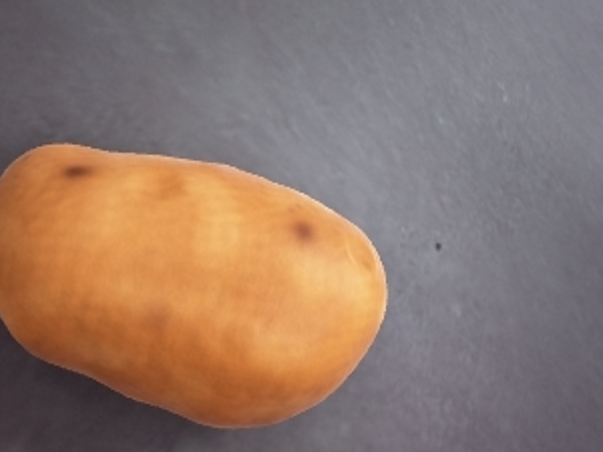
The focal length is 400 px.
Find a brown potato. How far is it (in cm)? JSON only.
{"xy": [230, 280], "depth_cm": 8.1}
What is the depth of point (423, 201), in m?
0.187
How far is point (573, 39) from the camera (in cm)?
30.7
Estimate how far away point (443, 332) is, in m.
0.167
